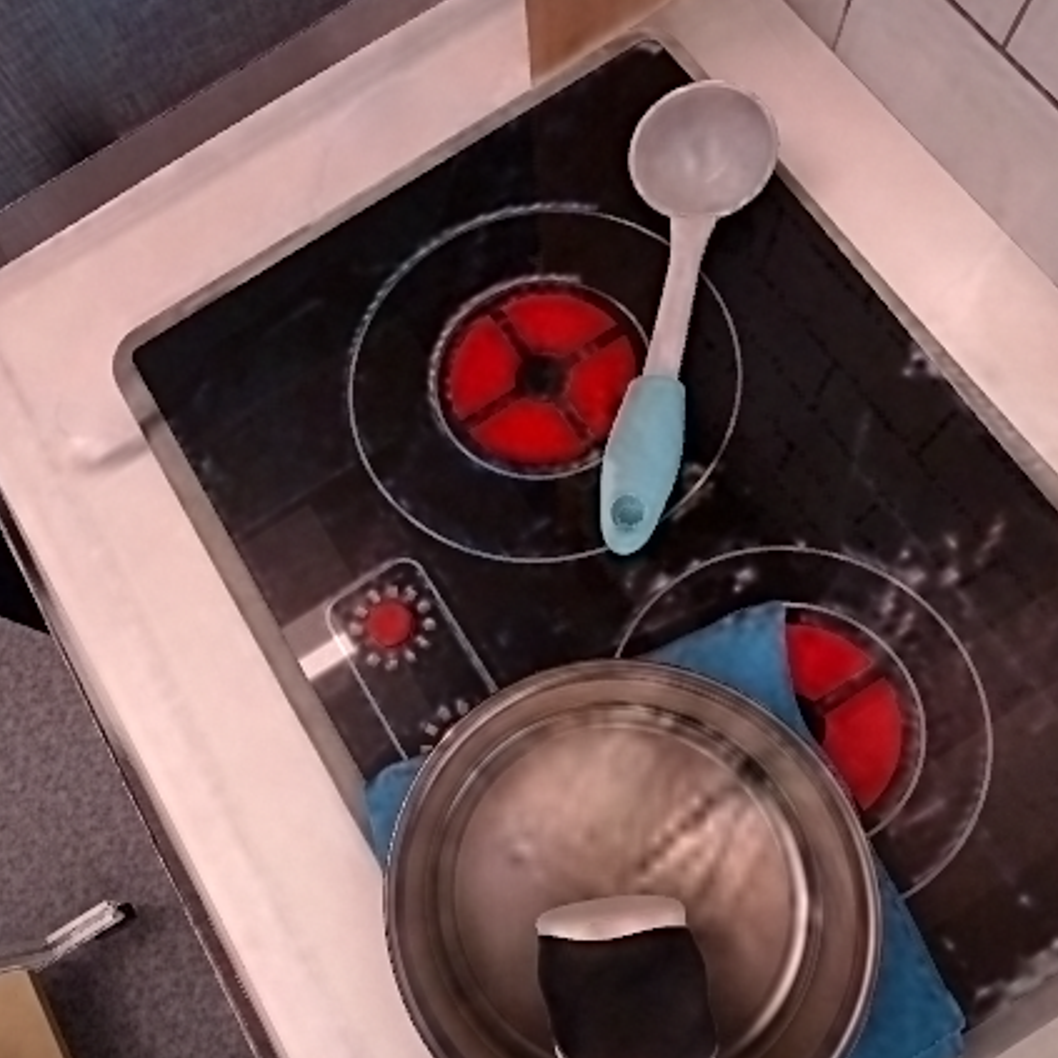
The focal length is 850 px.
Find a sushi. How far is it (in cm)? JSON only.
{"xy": [611, 954], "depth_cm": 16.4}
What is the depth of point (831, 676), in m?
0.207
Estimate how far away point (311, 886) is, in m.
0.213
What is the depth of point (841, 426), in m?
0.221
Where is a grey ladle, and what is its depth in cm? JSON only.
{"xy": [721, 128], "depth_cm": 23.2}
